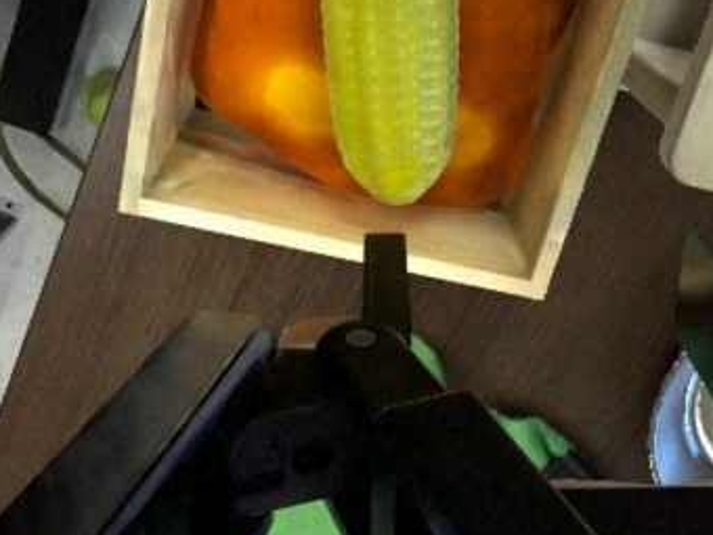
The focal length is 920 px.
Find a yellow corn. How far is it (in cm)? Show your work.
Location: (393, 57)
Endpoints: (321, 11), (458, 3)
Span in the image = √((458 - 321)² + (11 - 3)²) = 137 px
Actual span ≈ 3.3 cm
Distance = focal length × actual span / span in the image = 920 × 3.3 / 137 = 22.2 cm
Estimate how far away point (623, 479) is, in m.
0.388
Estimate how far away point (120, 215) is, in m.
0.329
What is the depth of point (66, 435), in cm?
36.8
